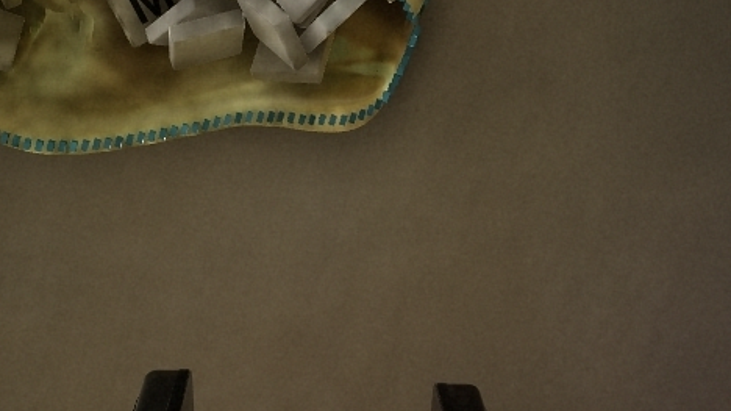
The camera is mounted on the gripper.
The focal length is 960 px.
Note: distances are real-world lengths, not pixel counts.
The direct distance between point x=117, y=199 and point x=231, y=383 works out to 7 cm.
Measured from the camera, point x=574, y=219 is 28 cm away.
Behind point x=72, y=116, at a greater camera distance, sits point x=117, y=199, by 4 cm.
The distance between the camera and point x=297, y=383 comes out to 30 cm.
Between point x=297, y=383 and point x=574, y=219, the distance is 10 cm.
The image puts point x=708, y=136 at a depth of 28 cm.
